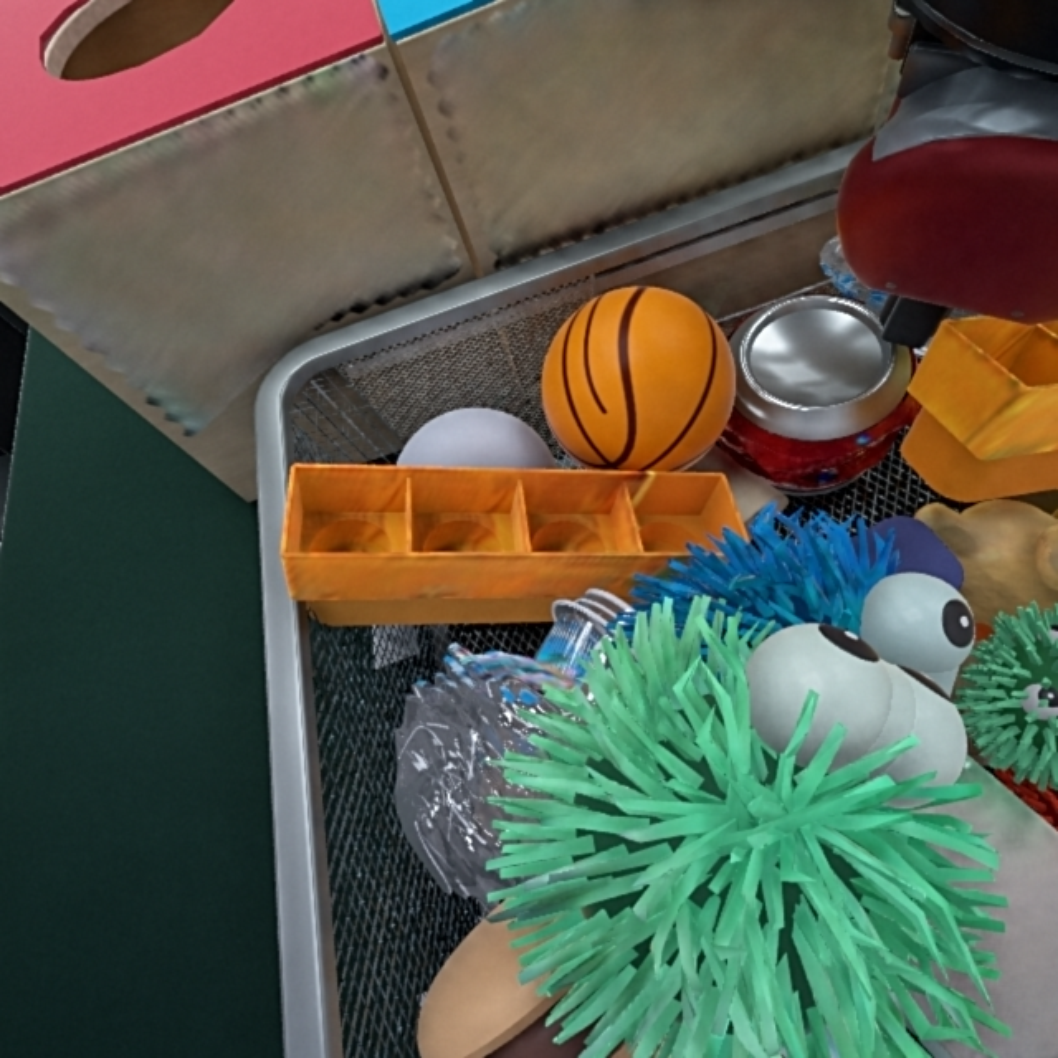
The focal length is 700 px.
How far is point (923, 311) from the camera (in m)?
0.188
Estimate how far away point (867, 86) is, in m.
0.206
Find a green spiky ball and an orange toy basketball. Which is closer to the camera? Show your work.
Green spiky ball: at (786, 858), depth ≈ 10.6 cm
Orange toy basketball: at (617, 392), depth ≈ 19.3 cm
Compare the depths: 10.6 < 19.3
Answer: green spiky ball
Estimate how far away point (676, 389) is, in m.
0.192
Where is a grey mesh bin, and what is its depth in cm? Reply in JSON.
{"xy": [296, 703], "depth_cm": 17.6}
